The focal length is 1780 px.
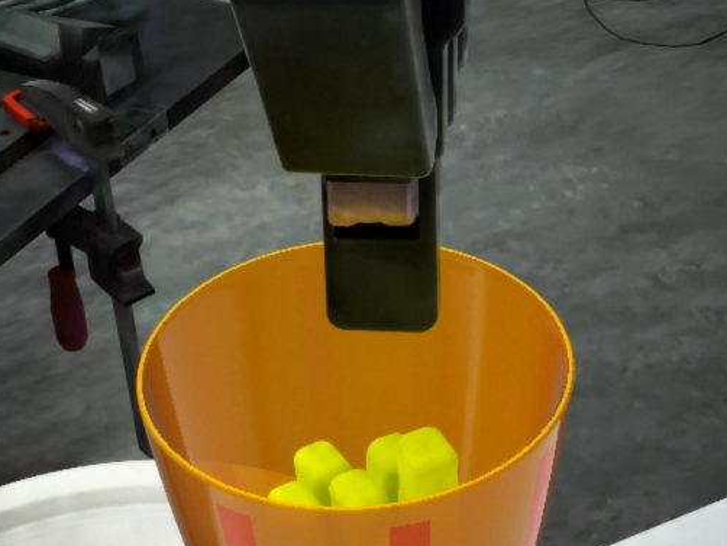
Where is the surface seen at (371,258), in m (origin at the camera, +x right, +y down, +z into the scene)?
(0.002, -0.003, 0.346)

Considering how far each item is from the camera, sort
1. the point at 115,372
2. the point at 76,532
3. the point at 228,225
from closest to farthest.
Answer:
1. the point at 76,532
2. the point at 115,372
3. the point at 228,225

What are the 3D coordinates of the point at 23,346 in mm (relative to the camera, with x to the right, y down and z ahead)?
(-411, 89, 2149)

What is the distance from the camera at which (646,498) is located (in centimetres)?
186.7

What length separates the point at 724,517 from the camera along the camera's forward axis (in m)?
0.582

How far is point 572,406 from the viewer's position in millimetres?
1998

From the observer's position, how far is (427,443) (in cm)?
32.9

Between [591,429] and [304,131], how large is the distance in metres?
1.695

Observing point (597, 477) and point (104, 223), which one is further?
point (597, 477)

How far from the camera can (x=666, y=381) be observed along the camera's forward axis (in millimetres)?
2024

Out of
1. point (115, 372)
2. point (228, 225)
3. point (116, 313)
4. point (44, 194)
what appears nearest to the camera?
point (44, 194)

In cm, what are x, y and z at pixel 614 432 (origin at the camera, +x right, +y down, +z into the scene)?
(27.7, 17.5, 195.7)

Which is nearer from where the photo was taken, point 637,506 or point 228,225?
point 637,506

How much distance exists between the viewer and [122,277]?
105.9cm

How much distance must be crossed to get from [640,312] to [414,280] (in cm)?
181.7

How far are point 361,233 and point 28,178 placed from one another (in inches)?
28.20

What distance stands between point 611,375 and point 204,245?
58.0cm

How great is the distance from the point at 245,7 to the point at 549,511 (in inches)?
64.17

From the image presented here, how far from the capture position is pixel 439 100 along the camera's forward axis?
12.70 inches

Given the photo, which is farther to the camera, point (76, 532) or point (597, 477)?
point (597, 477)

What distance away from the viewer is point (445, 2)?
31.3 cm

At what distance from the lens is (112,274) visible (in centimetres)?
105.3

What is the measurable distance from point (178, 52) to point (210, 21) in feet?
0.156
